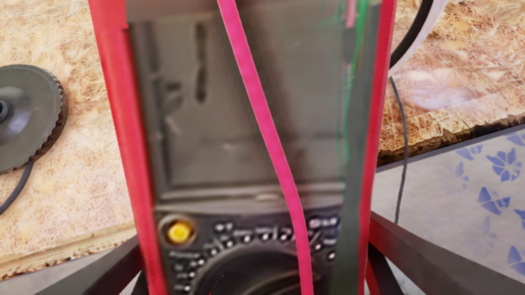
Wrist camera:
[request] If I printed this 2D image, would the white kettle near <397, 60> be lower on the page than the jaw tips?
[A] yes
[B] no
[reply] [B] no
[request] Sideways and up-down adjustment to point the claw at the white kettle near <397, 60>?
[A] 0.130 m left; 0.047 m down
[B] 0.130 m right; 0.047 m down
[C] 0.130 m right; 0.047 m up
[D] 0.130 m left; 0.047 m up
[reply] [C] 0.130 m right; 0.047 m up
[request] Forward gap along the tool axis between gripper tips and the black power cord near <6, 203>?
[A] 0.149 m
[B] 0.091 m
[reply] [A] 0.149 m
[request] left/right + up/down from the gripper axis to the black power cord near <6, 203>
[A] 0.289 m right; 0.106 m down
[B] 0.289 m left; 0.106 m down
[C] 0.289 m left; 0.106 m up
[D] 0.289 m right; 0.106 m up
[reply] [B] 0.289 m left; 0.106 m down
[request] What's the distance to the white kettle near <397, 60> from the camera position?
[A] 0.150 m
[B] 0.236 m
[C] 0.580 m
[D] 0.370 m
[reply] [B] 0.236 m
